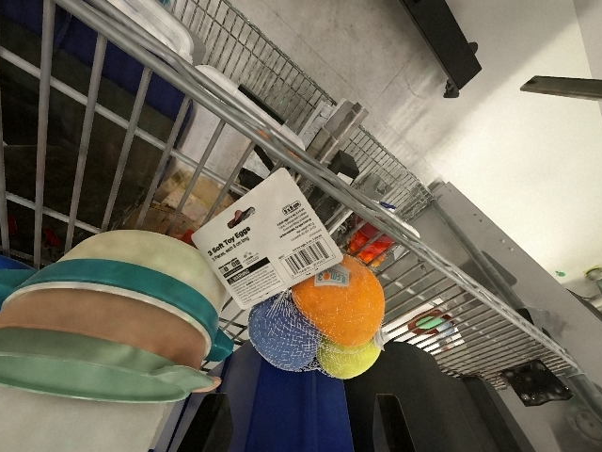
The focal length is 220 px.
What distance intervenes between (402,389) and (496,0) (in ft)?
3.27

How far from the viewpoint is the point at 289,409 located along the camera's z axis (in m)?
0.20

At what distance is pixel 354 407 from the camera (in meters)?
0.26

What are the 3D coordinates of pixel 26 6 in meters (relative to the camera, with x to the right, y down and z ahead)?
(-0.434, -0.352, 0.401)

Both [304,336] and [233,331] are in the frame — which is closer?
[304,336]

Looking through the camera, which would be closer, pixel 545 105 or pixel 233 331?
pixel 545 105

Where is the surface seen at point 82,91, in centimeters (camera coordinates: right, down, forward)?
(-41.1, -25.6, 46.6)

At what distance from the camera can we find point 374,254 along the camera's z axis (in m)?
0.68

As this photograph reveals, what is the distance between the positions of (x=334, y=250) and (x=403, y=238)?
0.228 ft

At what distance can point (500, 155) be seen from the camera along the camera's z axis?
2.739 feet

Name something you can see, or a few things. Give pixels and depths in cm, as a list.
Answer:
- pink bowl (159, 328): 14.0 cm

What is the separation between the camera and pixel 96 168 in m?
0.54

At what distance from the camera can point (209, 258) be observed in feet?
0.62

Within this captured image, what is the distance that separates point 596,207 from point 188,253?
1.74m

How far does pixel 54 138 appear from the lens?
53.4cm

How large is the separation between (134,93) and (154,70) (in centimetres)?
46.3

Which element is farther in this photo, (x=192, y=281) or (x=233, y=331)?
(x=233, y=331)

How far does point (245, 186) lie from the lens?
0.56 metres
